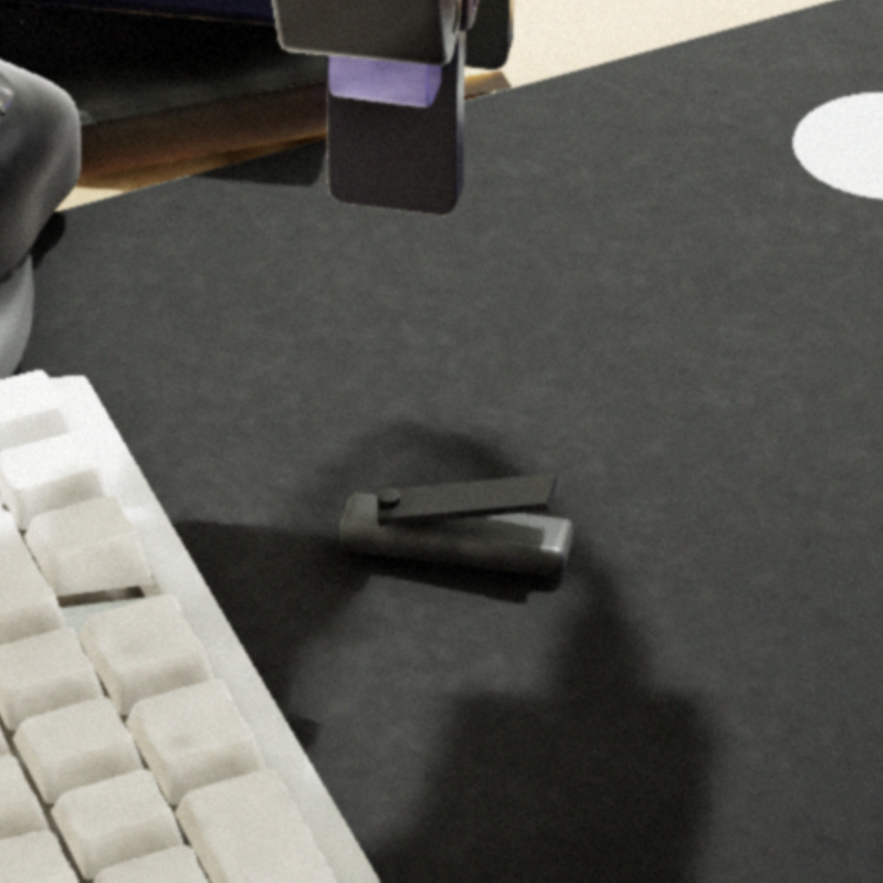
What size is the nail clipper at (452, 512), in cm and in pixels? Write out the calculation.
Physical size ≈ 4.0 cm
Opposite edges: (349, 499), (571, 527)
Size in pixels = √((571 - 349)² + (527 - 499)²) = 224 px
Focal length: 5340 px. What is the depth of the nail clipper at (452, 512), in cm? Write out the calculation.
Depth = focal length · physical size / size in pixels = 5340 · 4.0 / 224 = 95.4 cm
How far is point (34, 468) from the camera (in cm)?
91.5
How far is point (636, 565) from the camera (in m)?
0.937
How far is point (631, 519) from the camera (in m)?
0.948
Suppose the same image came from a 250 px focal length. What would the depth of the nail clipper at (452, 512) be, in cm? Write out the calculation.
Depth = focal length · physical size / size in pixels = 250 · 4.0 / 224 = 4.5 cm
